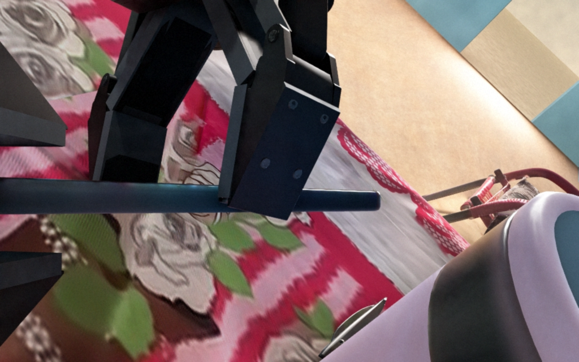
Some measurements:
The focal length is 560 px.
Checking: how far is the point at <245, 61> from my camera right now? 17.7 centimeters or so.
Checking: how far is the point at <306, 152> from my camera right now? 17.8 centimeters or so.
Checking: how far is the point at <326, 87> from my camera right now? 17.8 centimeters or so.
Checking: how far is the point at <241, 146> from my camera right now? 17.0 centimeters or so.
Checking: how far is the point at <57, 181> from my camera right now? 13.7 centimeters or so.
Checking: how far is the point at <375, 194> from my camera right now? 23.3 centimeters or so.
distance the point at <241, 146> and the point at <326, 87> Roughly 3.4 centimeters in a straight line.
